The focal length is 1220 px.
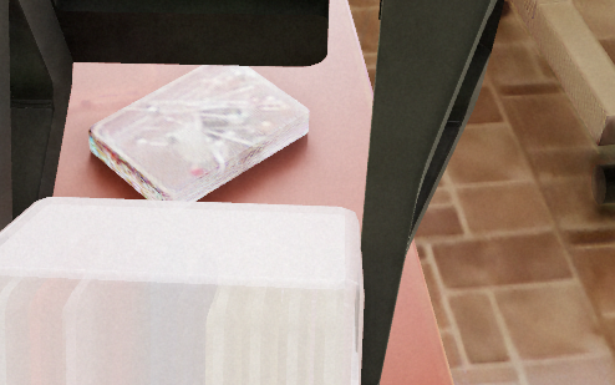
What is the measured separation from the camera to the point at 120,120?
497 mm

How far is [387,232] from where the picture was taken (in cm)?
18.3

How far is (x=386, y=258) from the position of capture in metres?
0.18

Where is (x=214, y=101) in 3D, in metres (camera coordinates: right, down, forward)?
(-0.039, -0.038, 0.508)

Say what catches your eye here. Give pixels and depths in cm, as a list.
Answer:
- clear pin box (181, 155): 48.3 cm
- translucent plastic box (76, 384): 16.0 cm

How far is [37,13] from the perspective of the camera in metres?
0.21

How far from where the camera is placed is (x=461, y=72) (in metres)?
0.18

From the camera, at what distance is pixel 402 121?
184 mm

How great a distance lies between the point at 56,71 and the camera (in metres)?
0.23

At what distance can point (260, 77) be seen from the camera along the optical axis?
1.705ft

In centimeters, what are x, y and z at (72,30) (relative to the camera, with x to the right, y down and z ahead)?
(-4.6, -3.2, 23.7)

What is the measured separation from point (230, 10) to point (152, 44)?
20 mm
